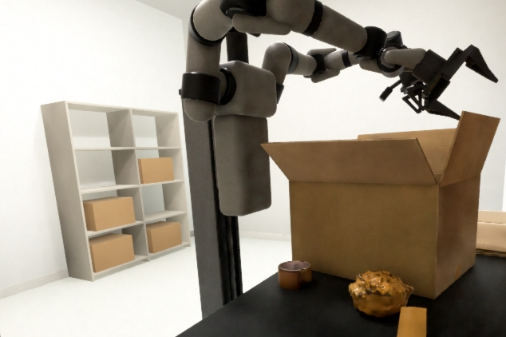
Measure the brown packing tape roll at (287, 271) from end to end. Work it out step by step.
Actual size ≈ 8.0 cm
Edge pixels: (278, 275), (311, 274)
Size in pixels = √((311 - 278)² + (275 - 274)²) = 33 px
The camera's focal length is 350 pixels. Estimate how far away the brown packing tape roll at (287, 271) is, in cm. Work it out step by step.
Distance from the camera = focal length × actual size / size in pixels = 350 × 8.0 / 33 = 84.8 cm
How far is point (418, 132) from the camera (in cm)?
109.3
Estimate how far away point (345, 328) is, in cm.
66.2
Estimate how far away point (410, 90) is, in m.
1.11
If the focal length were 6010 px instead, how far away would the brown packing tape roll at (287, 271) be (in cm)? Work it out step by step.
Distance from the camera = focal length × actual size / size in pixels = 6010 × 8.0 / 33 = 1457.0 cm
